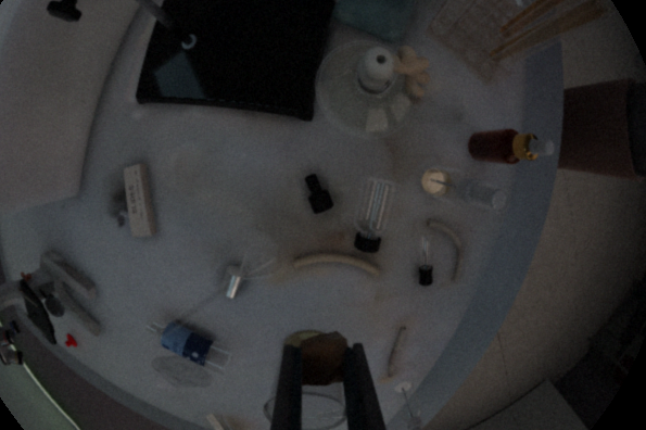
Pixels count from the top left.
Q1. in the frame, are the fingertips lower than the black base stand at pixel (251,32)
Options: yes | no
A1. yes

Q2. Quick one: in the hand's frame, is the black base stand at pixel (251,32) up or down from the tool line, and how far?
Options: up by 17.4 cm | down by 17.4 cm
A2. up by 17.4 cm

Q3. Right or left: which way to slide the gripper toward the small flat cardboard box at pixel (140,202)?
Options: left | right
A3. left

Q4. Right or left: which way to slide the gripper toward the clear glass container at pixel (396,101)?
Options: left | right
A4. right

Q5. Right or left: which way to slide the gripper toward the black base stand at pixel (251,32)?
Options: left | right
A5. left

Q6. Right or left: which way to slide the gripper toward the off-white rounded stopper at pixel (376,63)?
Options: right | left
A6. right

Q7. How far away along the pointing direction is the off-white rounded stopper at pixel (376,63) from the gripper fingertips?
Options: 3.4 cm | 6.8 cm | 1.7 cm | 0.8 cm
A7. 6.8 cm

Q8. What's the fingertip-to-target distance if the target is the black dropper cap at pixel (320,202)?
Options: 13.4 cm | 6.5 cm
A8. 13.4 cm

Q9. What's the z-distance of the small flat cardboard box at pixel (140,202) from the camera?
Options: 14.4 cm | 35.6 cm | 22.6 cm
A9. 22.6 cm

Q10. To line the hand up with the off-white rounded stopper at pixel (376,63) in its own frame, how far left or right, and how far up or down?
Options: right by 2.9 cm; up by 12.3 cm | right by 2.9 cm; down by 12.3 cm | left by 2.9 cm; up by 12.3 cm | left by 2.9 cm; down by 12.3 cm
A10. right by 2.9 cm; up by 12.3 cm

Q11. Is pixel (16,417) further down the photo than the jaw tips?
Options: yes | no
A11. yes

